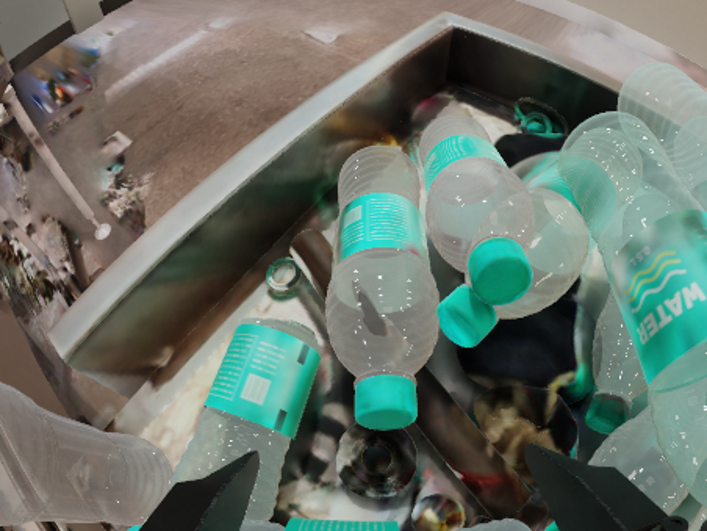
**How far off is the spot at pixel 213,516 from the plastic bottle at 477,188? Answer in inches. Round it. Format: JSON**
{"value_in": 7}

**Which is more close to camera, the plastic bottle at 477,188 or the spot at pixel 374,439? Format: JSON**
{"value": "plastic bottle at 477,188"}

**Depth to the spot at pixel 573,357, please. Answer in inches. Round it. Format: JSON**
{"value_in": 9}

